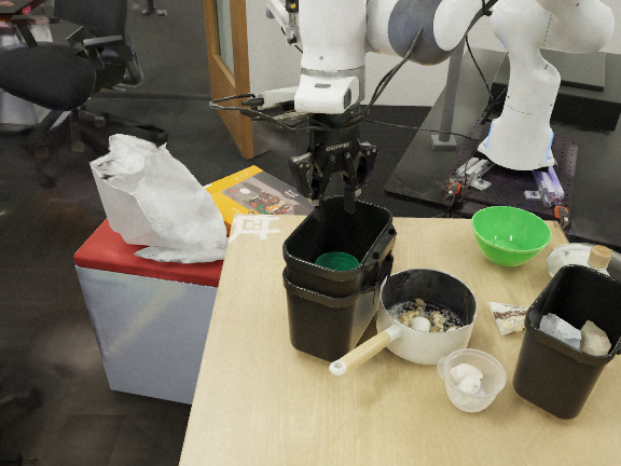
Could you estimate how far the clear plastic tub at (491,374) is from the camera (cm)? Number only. 91.0
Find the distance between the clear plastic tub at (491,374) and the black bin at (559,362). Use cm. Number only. 12.2
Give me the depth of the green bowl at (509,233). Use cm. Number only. 124.8
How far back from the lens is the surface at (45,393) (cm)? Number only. 183.9
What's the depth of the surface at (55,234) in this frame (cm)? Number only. 250.5
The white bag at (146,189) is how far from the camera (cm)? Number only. 135.0
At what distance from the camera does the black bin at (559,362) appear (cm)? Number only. 81.6
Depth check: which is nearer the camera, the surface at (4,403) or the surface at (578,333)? surface at (578,333)
